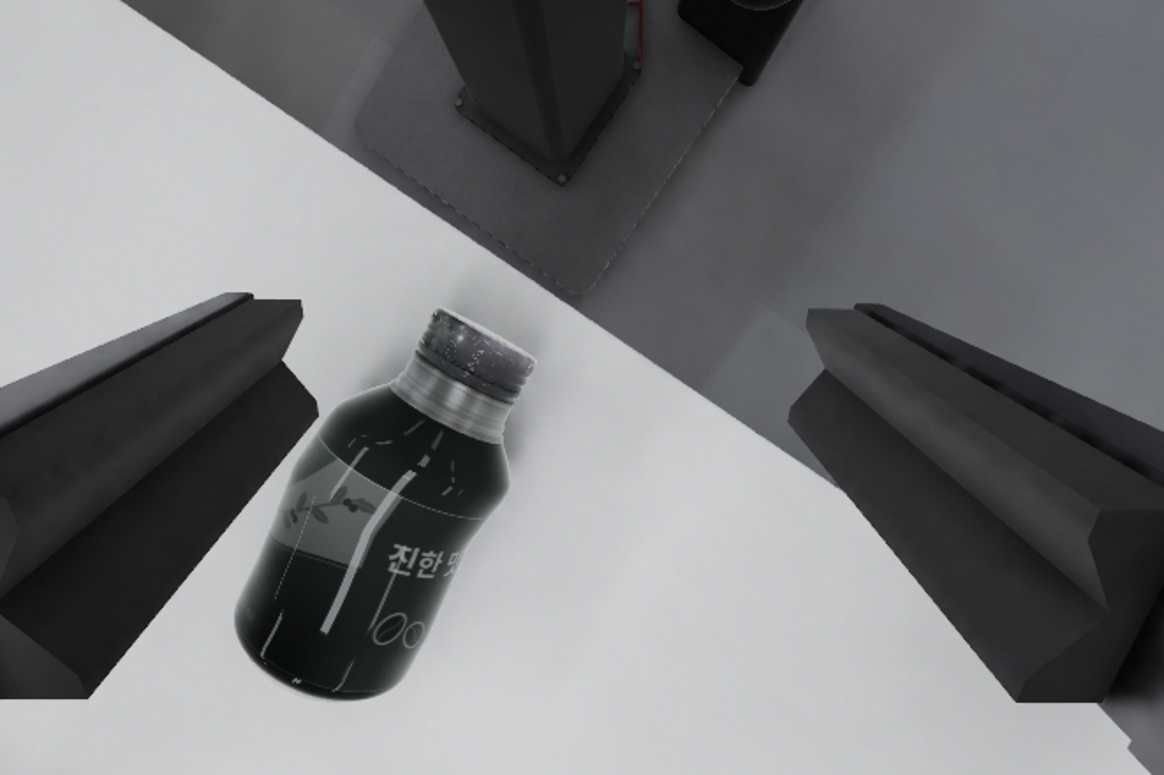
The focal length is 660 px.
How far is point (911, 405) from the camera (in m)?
0.073
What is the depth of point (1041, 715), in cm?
26.8
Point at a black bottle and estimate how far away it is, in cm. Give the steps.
Position in the image: (360, 613)
Edge pixels: (284, 688), (457, 377)
Apparent span = sqrt((457 - 284)^2 + (688 - 377)^2) = 356 px
Physical span ≈ 11.3 cm
Depth = focal length * physical span / apparent span = 660 * 11.3 / 356 = 20.9 cm
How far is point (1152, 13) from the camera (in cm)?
92.6
